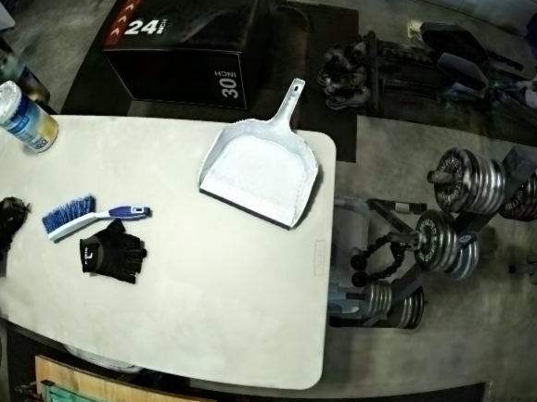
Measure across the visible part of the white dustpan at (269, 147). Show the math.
Physical span ~ 33.5 cm
Edge pixels: (242, 210), (299, 79)
Apparent span = sqrt((299 - 242)**2 + (210 - 79)**2) = 143 px
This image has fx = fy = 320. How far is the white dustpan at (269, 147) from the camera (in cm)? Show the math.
Depth = focal length * physical span / apparent span = 320 * 33.5 / 143 = 75.0 cm
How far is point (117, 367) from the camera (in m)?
0.752
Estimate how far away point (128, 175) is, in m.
0.678
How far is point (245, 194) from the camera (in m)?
0.690
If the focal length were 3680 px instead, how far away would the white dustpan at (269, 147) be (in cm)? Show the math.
Depth = focal length * physical span / apparent span = 3680 * 33.5 / 143 = 862.1 cm
